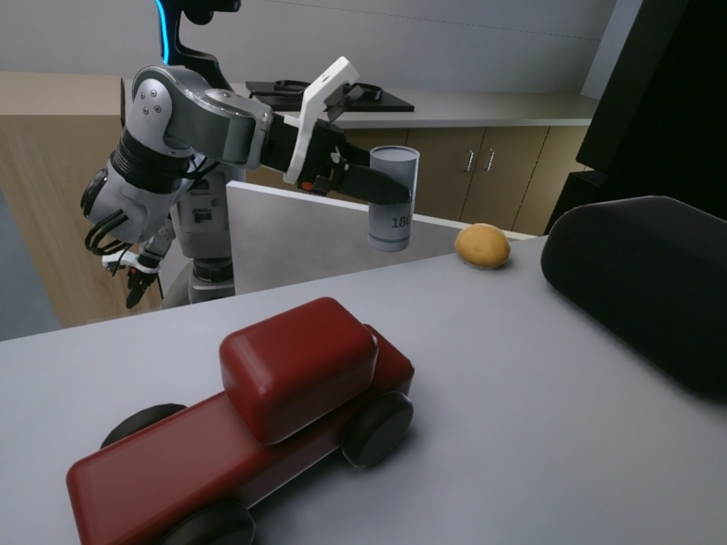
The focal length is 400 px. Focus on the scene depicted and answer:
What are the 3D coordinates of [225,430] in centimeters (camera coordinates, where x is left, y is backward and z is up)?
(6.3, -18.0, -7.2)

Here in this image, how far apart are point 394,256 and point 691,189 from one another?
0.367m

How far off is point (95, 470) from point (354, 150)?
340 mm

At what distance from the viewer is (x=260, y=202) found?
21.70 inches

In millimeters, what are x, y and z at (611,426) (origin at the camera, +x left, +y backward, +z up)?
(-167, -269, -104)

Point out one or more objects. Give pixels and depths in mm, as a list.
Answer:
- bread roll (485, 239): 402 mm
- red toy vehicle (189, 497): 156 mm

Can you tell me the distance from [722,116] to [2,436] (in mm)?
683

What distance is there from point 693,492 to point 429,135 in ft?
6.212

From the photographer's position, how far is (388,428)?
21.1 centimetres

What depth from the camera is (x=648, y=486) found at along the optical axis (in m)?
0.236

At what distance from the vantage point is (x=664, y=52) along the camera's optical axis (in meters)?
0.477

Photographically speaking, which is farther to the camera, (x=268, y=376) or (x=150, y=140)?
(x=150, y=140)

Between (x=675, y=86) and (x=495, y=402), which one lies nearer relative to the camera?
(x=495, y=402)

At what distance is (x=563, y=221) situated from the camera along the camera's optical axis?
35.9 centimetres

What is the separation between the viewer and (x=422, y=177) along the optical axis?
2.074m

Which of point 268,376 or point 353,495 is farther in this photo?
point 353,495

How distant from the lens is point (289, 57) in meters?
2.036

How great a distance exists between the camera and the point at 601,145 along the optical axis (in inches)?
22.11
